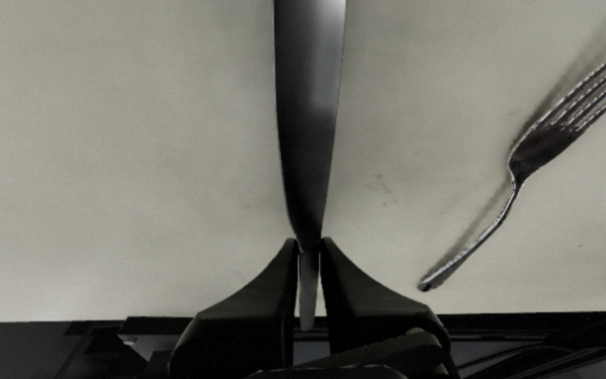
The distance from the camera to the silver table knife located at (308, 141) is 6.1 centimetres.
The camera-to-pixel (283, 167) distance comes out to 6.3 centimetres.
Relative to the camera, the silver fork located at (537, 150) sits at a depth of 10.2 centimetres.
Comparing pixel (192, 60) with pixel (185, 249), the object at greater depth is pixel (185, 249).
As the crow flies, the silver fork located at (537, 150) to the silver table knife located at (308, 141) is 11.9 centimetres.
